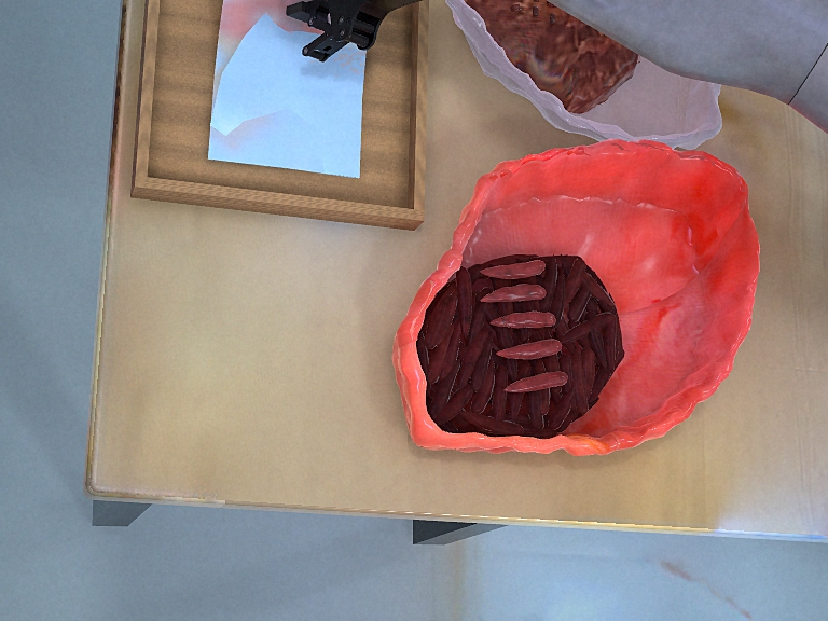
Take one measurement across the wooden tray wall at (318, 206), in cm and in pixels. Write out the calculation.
True size ≈ 20.9 cm
Opposite edges: (134, 185), (424, 219)
Size in the image = √((424 − 134)² + (219 − 185)²) = 292 px
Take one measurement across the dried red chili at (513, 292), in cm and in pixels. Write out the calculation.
True size ≈ 4.4 cm
Opposite edges: (487, 295), (545, 290)
Size in the image = √((545 − 487)² + (295 − 290)²) = 58 px
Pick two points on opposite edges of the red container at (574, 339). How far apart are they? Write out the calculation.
True size ≈ 23.3 cm
Opposite edges: (572, 454), (580, 145)
Size in the image = √((580 − 572)² + (454 − 145)²) = 309 px
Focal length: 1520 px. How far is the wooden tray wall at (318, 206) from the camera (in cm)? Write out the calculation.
Depth = focal length × true size ÷ size in the image = 1520 × 20.9 ÷ 292 = 108.8 cm
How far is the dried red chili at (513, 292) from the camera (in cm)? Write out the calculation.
Depth = focal length × true size ÷ size in the image = 1520 × 4.4 ÷ 58 = 115.3 cm
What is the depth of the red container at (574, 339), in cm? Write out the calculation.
Depth = focal length × true size ÷ size in the image = 1520 × 23.3 ÷ 309 = 114.6 cm
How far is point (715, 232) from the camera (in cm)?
118.0
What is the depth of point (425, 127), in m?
1.128
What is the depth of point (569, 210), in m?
1.171
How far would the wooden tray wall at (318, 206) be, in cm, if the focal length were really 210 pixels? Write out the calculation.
Depth = focal length × true size ÷ size in the image = 210 × 20.9 ÷ 292 = 15.0 cm
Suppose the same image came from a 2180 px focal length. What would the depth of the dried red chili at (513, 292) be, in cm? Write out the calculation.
Depth = focal length × true size ÷ size in the image = 2180 × 4.4 ÷ 58 = 165.4 cm
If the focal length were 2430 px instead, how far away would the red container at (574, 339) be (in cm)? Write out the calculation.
Depth = focal length × true size ÷ size in the image = 2430 × 23.3 ÷ 309 = 183.2 cm
